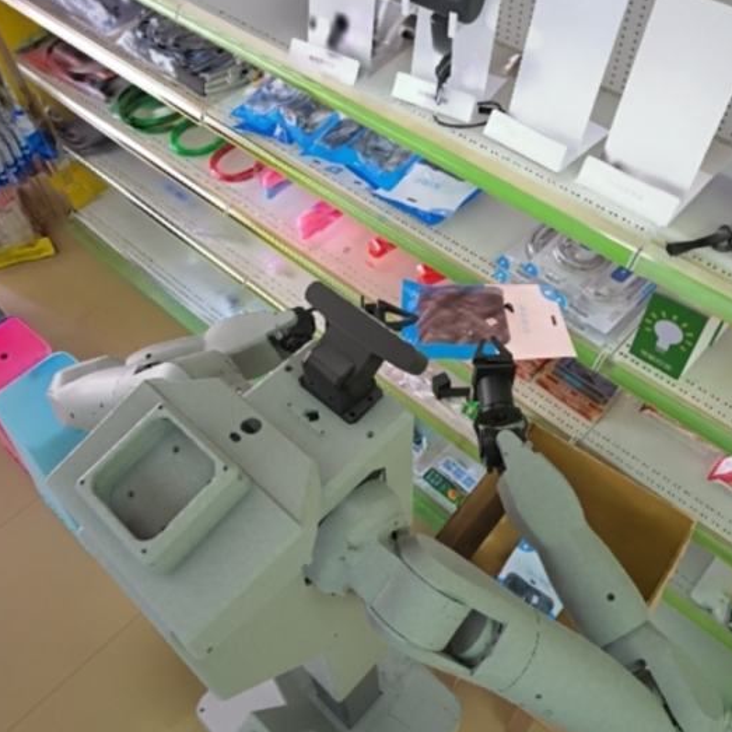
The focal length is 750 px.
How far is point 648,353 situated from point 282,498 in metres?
0.878

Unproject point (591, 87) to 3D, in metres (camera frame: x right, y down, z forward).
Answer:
(0.380, -0.470, 1.257)

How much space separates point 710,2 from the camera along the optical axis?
1076 mm

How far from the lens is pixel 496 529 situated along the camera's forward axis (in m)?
1.988

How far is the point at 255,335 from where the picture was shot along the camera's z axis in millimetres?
1319

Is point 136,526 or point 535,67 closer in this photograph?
point 136,526

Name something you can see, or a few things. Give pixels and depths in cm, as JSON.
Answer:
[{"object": "plastic packet", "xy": [538, 312], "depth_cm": 135.9}, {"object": "hair dryer stand", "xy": [672, 83], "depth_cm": 116.9}]

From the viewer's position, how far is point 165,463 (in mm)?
805

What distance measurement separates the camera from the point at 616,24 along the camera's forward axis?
117.7cm

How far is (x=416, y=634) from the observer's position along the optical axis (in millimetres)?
867

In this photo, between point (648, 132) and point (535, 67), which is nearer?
point (648, 132)

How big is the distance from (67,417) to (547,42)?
104.6cm

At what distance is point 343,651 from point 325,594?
0.304 metres

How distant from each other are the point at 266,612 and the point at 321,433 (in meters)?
0.234

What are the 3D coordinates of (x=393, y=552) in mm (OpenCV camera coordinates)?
(33, 221, 893)

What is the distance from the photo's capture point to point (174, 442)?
2.676 feet

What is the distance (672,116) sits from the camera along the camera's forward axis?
1195mm

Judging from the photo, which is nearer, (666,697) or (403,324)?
(666,697)
